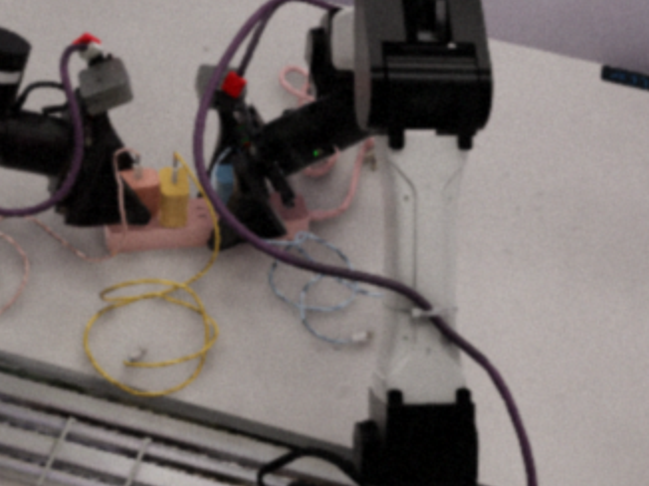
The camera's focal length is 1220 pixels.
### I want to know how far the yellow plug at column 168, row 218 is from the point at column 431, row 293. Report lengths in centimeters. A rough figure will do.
38

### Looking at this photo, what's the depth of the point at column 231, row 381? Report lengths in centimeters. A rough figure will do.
110

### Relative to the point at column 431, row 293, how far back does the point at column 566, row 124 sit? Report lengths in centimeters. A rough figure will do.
56

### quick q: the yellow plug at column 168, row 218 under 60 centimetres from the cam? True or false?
False.

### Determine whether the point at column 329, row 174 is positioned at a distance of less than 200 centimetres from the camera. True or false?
True.

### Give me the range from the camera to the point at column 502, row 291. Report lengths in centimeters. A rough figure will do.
123

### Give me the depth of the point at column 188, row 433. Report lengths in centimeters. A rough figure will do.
107

